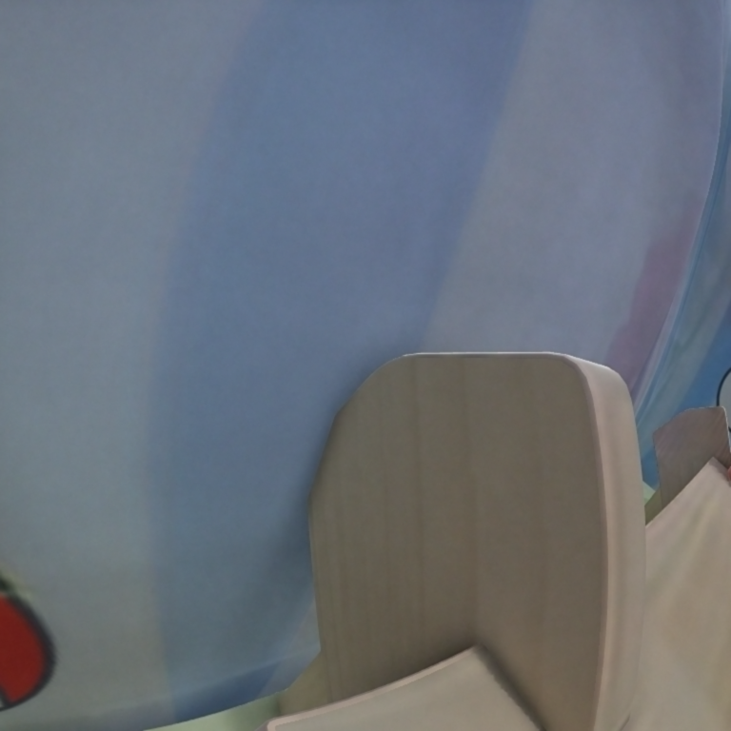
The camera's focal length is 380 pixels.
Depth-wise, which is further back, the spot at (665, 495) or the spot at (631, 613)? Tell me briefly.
The spot at (665, 495) is more distant.
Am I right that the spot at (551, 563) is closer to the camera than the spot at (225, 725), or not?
yes
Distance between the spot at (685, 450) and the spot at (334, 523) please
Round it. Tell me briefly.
It comes to 33 centimeters.
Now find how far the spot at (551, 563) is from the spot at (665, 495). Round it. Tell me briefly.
Roughly 34 centimeters in a straight line.
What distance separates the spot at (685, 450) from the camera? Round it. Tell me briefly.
Approximately 24 centimeters.
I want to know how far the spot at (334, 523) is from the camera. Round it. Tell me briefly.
Looks like 8 centimeters.
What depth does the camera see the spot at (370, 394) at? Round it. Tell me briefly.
I'd say 7 centimeters.
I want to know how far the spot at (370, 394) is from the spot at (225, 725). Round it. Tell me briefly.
Roughly 15 centimeters.
